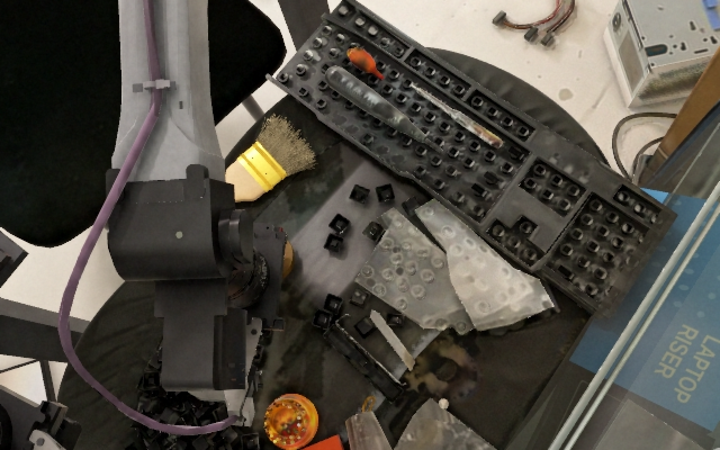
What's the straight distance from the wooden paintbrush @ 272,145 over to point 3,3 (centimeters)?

roughly 44.0 cm

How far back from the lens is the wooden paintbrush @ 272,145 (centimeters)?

roughly 74.3 cm

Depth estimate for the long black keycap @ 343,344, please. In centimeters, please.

roughly 69.4 cm

